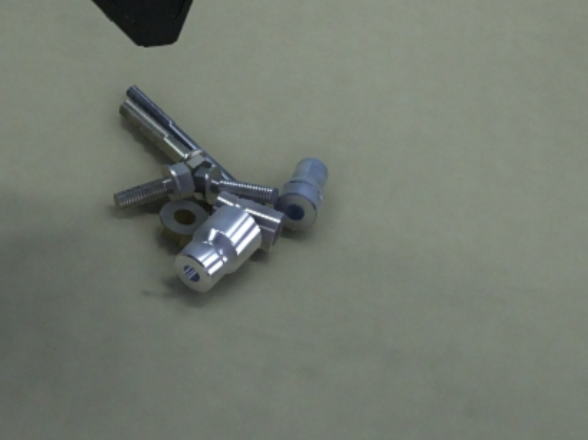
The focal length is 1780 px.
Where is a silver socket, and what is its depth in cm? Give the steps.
Pixel: (214, 245)
Opposite edges: (184, 281), (250, 215)
Apparent size = √((250 − 184)² + (281 − 215)²) = 93 px
Physical size ≈ 2.8 cm
Distance from the camera = focal length × physical size ÷ apparent size = 1780 × 2.8 ÷ 93 = 53.6 cm
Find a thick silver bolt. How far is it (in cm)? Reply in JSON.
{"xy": [155, 130], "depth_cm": 56.8}
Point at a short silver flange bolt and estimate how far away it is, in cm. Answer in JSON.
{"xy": [173, 179], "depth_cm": 54.5}
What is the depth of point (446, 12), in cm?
66.3
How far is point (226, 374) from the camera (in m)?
0.505
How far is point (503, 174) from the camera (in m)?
0.598
